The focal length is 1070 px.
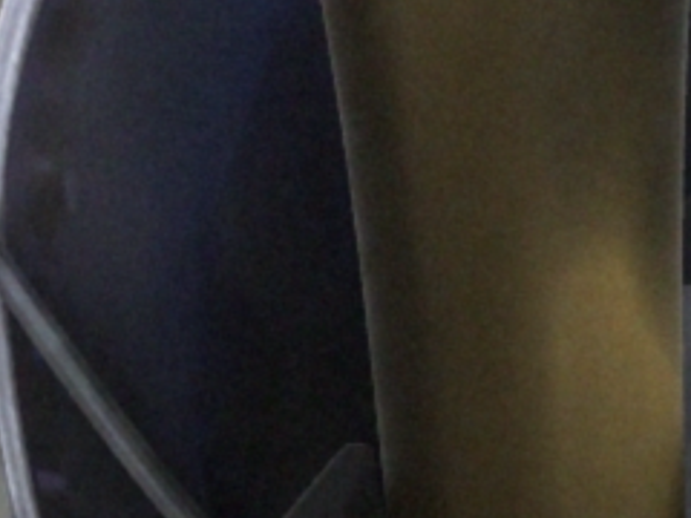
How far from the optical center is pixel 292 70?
166 millimetres

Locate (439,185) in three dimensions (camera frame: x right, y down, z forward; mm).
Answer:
(7, -5, 79)

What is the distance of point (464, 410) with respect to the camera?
0.273 feet

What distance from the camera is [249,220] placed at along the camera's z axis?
0.566 feet

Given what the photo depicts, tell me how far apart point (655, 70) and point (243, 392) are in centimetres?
11.6

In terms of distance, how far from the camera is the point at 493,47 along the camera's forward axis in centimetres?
7.4

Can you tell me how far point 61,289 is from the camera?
7.47 inches

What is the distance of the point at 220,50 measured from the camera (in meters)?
0.169

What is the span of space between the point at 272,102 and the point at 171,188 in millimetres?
22

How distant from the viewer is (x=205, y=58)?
0.170 m

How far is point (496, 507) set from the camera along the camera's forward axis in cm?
8.4

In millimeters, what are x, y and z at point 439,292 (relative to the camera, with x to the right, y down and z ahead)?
(7, 3, 81)

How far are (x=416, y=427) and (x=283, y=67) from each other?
9.2 cm

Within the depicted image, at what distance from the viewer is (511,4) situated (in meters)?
0.073

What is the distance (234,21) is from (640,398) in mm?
105

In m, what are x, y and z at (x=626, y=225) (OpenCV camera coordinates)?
(0.021, -0.002, 0.079)
